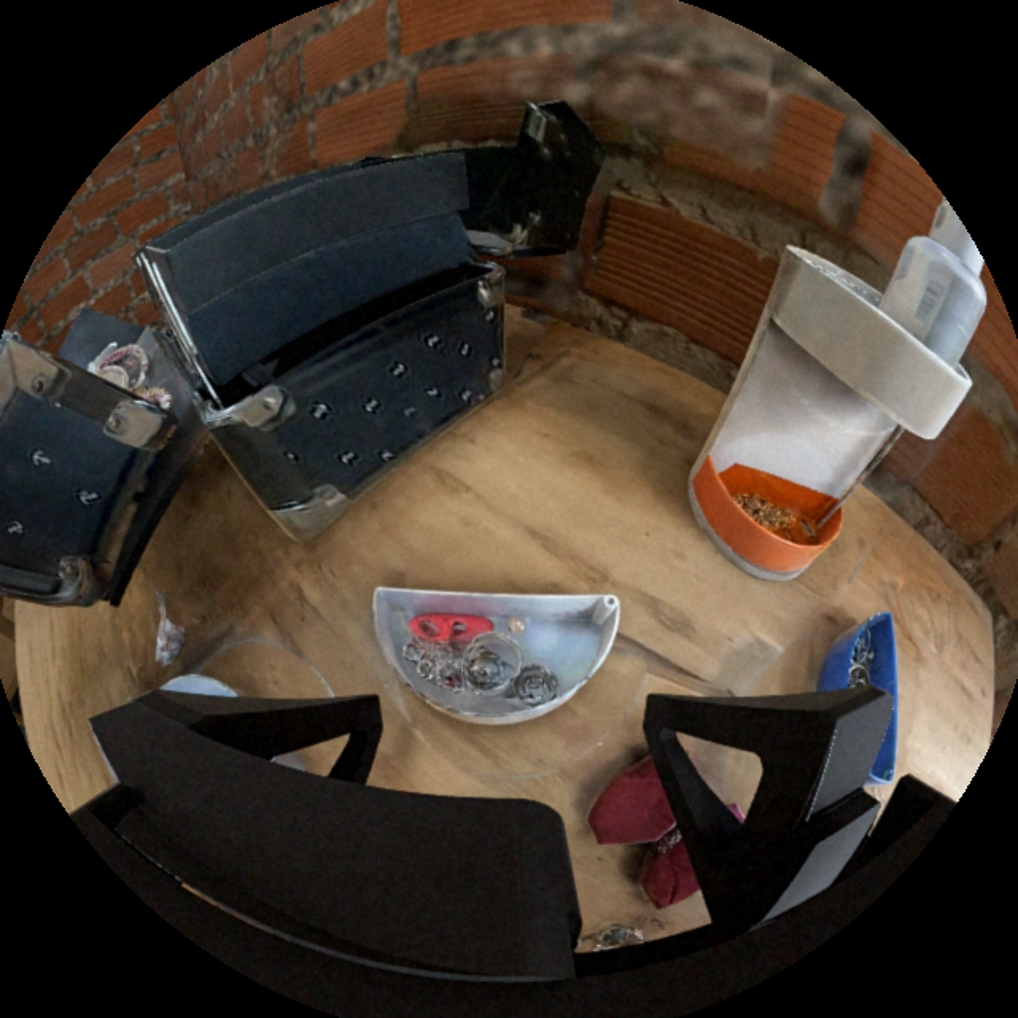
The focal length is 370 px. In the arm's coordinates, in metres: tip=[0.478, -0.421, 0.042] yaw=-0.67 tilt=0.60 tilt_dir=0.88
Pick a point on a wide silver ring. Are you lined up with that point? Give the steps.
Wide silver ring: at (511, 672)
Going straight down, the gripper lands at: (511, 724)
Error right in the picture ≈ 0.000 m
Error up in the picture ≈ 0.022 m
Picture right, in the arm's axes = (cos(yaw), sin(yaw)) = (cos(-0.67), sin(-0.67)) = (0.784, -0.621)
Picture up, in the arm's axes = (-sin(yaw), cos(yaw)) = (0.621, 0.784)
Move = error right × picture right + error up × picture up = 0.000 × (0.784, -0.621) + 0.022 × (0.621, 0.784) = (0.014, 0.017) m
Goal = tip + move = (0.478, -0.421) + (0.014, 0.017) = (0.492, -0.404) m
Distance to move = √(0.014² + 0.017²) = 0.022 m
Lined up (within 0.02 m)? 0.022 ≥ 0.02, so no
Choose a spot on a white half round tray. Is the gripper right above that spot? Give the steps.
White half round tray: at (586, 638)
Going straight down, the gripper lands at: (511, 724)
Error right in the picture ≈ 0.033 m
Error up in the picture ≈ 0.036 m
Picture right, in the arm's axes = (cos(yaw), sin(yaw)) = (cos(-0.67), sin(-0.67)) = (0.784, -0.621)
Picture up, in the arm's axes = (-sin(yaw), cos(yaw)) = (0.621, 0.784)
Move = error right × picture right + error up × picture up = 0.033 × (0.784, -0.621) + 0.036 × (0.621, 0.784) = (0.048, 0.008) m
Goal = tip + move = (0.478, -0.421) + (0.048, 0.008) = (0.526, -0.413) m
Distance to move = √(0.048² + 0.008²) = 0.049 m
Lined up (within 0.02 m)? 0.049 ≥ 0.02, so no
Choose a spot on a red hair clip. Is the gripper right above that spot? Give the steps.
Red hair clip: at (444, 630)
Going straight down, the gripper lands at: (511, 724)
Error right in the picture ≈ -0.028 m
Error up in the picture ≈ 0.039 m
Picture right, in the arm's axes = (cos(yaw), sin(yaw)) = (cos(-0.67), sin(-0.67)) = (0.784, -0.621)
Picture up, in the arm's axes = (-sin(yaw), cos(yaw)) = (0.621, 0.784)
Move = error right × picture right + error up × picture up = -0.028 × (0.784, -0.621) + 0.039 × (0.621, 0.784) = (0.002, 0.048) m
Goal = tip + move = (0.478, -0.421) + (0.002, 0.048) = (0.480, -0.373) m
Distance to move = √(0.002² + 0.048²) = 0.048 m
Lined up (within 0.02 m)? 0.048 ≥ 0.02, so no
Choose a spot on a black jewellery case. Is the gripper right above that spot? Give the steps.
Black jewellery case: at (345, 303)
Going straight down, the gripper lands at: (511, 724)
Error right in the picture ≈ -0.079 m
Error up in the picture ≈ 0.156 m
Picture right, in the arm's axes = (cos(yaw), sin(yaw)) = (cos(-0.67), sin(-0.67)) = (0.784, -0.621)
Picture up, in the arm's axes = (-sin(yaw), cos(yaw)) = (0.621, 0.784)
Move = error right × picture right + error up × picture up = -0.079 × (0.784, -0.621) + 0.156 × (0.621, 0.784) = (0.035, 0.171) m
Goal = tip + move = (0.478, -0.421) + (0.035, 0.171) = (0.513, -0.250) m
Distance to move = √(0.035² + 0.171²) = 0.175 m
Lined up (within 0.02 m)? 0.175 ≥ 0.02, so no
